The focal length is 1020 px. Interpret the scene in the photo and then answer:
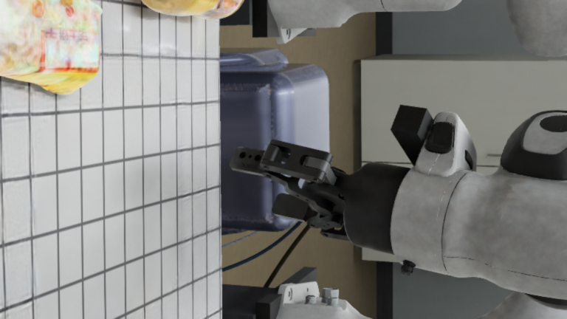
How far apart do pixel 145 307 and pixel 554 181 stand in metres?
0.410

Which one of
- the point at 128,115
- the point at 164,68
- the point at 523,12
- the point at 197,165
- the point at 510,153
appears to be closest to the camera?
the point at 510,153

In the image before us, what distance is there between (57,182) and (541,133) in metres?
0.395

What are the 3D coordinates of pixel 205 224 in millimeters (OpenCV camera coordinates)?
(-85, 71, 1118)

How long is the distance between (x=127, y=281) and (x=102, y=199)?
0.094 meters

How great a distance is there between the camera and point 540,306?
1164 millimetres

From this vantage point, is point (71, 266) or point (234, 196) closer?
point (71, 266)

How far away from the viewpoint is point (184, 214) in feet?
3.493

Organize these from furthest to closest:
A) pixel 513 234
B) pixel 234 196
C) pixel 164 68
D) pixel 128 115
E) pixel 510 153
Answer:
pixel 234 196 > pixel 164 68 > pixel 128 115 > pixel 510 153 > pixel 513 234

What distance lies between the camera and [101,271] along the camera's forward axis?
2.949 ft

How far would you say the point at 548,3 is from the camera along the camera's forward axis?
115.6cm

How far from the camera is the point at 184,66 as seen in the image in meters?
1.052

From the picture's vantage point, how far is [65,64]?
2.507 ft

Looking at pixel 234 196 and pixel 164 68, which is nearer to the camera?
pixel 164 68

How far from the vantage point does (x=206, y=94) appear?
43.62 inches

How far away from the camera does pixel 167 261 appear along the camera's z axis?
102.9cm

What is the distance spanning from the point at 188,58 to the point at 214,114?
0.092 m

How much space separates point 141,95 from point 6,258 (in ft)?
0.827

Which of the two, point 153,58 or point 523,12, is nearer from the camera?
point 153,58

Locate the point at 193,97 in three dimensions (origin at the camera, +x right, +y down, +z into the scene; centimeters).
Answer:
(-9.5, -6.5, 107.4)

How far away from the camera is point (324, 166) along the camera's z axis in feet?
2.777

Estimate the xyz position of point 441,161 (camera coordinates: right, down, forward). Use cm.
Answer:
(13.0, 0.2, 83.8)

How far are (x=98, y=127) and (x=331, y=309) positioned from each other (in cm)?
52.1
